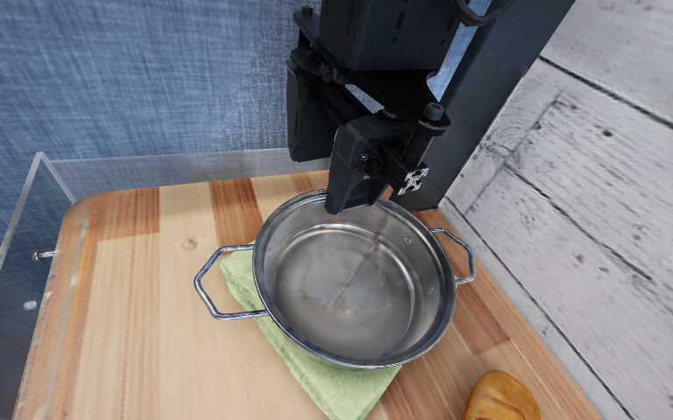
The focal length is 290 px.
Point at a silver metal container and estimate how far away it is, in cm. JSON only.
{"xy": [355, 315], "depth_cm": 15.5}
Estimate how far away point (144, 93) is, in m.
0.21
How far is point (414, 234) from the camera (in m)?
0.17
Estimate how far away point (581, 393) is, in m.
0.16
